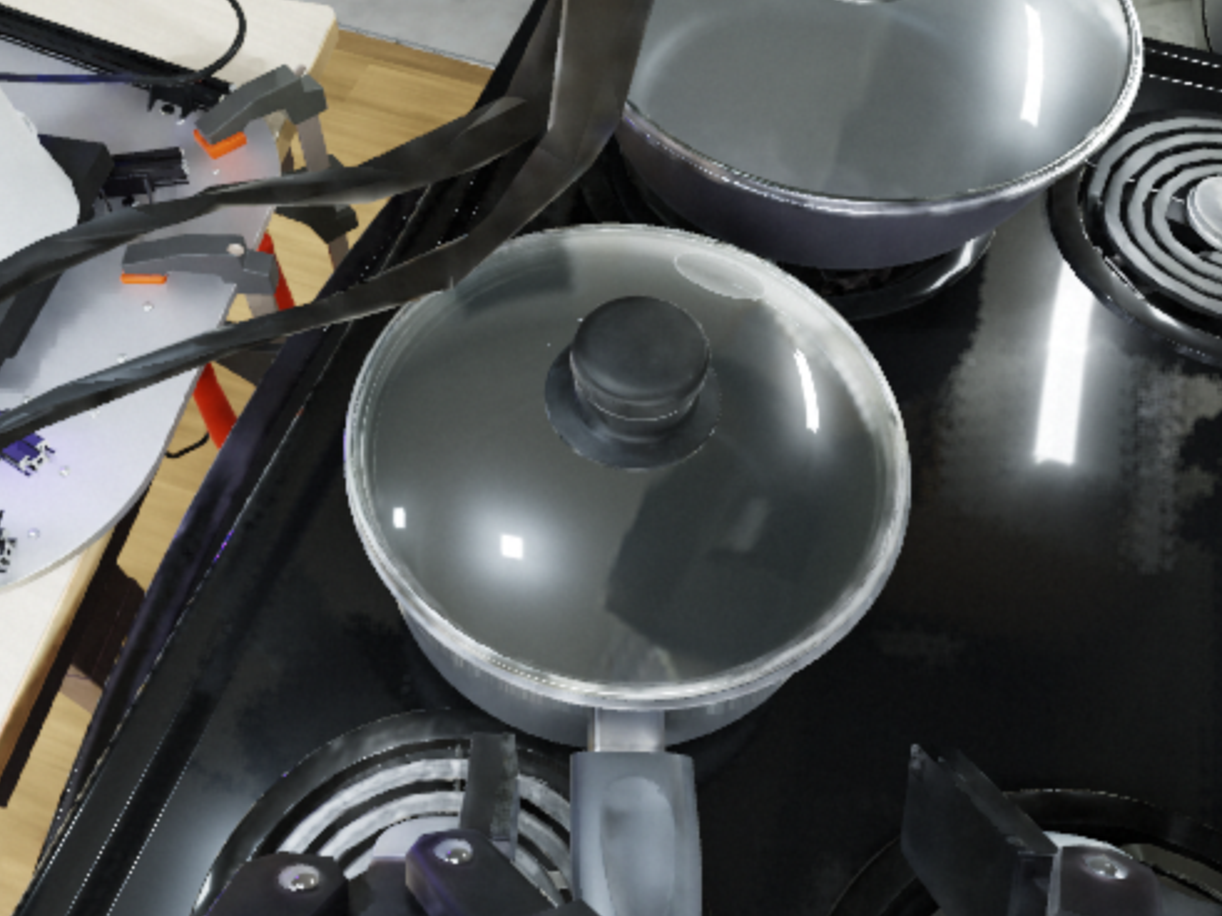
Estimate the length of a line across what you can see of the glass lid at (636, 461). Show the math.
True size ≈ 18.7 cm
Opposite edges: (345, 461), (907, 461)
Size in the image = 907 - 345 = 562 px
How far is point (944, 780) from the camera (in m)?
0.15
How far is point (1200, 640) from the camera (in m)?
0.38
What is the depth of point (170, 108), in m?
0.64
